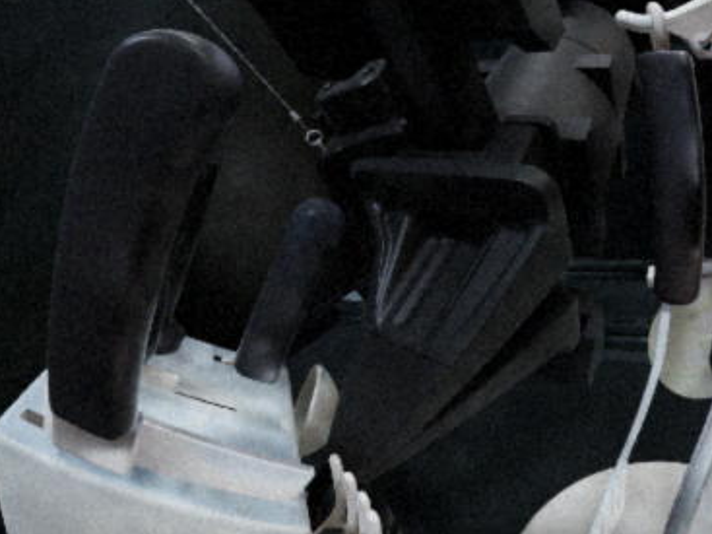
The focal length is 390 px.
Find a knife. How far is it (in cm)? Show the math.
Position in the image: (270, 348)
Opposite edges: (246, 376), (333, 202)
Apparent size = √((333 − 246)² + (376 − 202)²) = 195 px
Real size ≈ 5.4 cm
Depth = focal length × real size / apparent size = 390 × 5.4 / 195 = 10.8 cm
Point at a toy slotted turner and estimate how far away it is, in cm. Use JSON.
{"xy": [662, 107], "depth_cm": 6.0}
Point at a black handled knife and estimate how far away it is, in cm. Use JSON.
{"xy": [94, 342], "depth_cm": 4.1}
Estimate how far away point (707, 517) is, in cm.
6.7
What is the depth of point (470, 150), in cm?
8.4
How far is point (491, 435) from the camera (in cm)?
21.2
